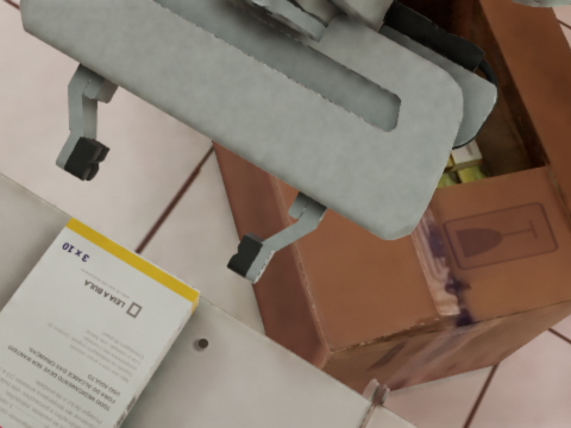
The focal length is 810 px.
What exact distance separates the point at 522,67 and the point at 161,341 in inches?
25.78

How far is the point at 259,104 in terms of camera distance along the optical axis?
1.134ft

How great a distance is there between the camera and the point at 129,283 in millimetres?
369

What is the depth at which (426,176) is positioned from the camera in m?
0.339

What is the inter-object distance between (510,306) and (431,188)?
47.3cm

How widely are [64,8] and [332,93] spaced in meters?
0.123

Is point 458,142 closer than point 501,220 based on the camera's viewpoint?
Yes

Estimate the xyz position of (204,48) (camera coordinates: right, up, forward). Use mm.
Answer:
(-35, 71, 348)

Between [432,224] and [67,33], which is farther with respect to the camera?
[432,224]

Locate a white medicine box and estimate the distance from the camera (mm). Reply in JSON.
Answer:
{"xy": [69, 352], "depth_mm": 353}

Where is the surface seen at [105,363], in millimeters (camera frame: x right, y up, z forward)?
(-79, -65, 354)

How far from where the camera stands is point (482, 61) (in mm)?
351

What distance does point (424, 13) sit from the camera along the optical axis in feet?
3.386

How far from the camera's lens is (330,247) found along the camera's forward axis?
76.8cm

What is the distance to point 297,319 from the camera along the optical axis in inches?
32.21

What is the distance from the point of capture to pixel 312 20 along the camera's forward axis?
0.337 meters

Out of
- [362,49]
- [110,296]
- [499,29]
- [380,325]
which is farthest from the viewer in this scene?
[499,29]

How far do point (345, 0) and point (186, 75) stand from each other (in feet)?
0.246
